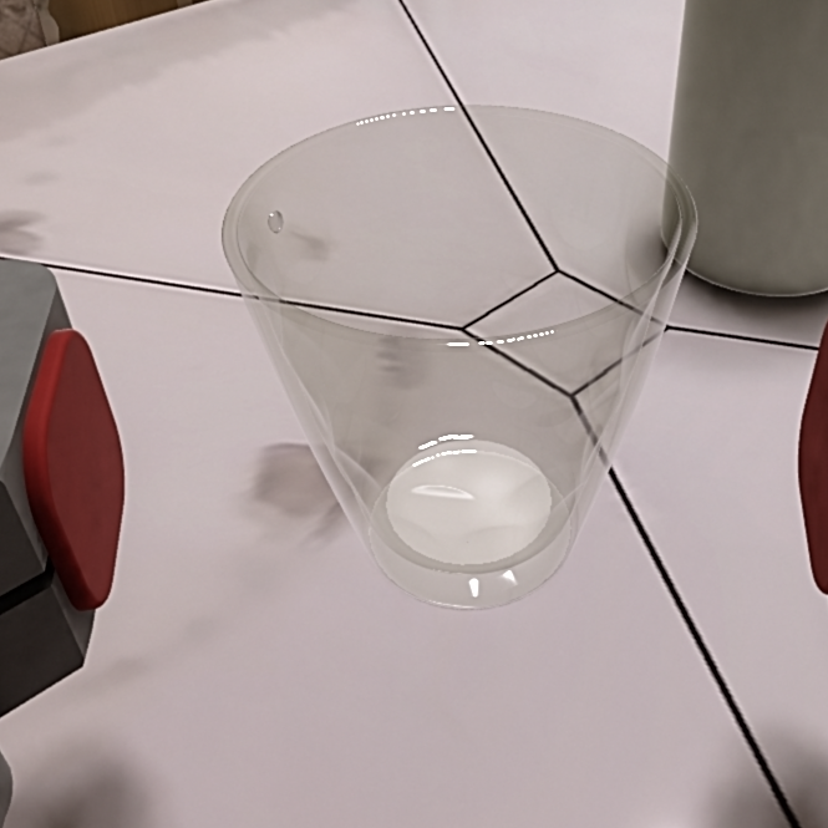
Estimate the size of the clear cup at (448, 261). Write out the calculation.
True size ≈ 9.3 cm
Opposite edges: (352, 526), (505, 107)
Size in pixels = √((505 - 352)² + (526 - 107)²) = 446 px
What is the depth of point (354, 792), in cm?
17.2
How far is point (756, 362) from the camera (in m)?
0.266
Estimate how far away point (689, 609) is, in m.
0.201
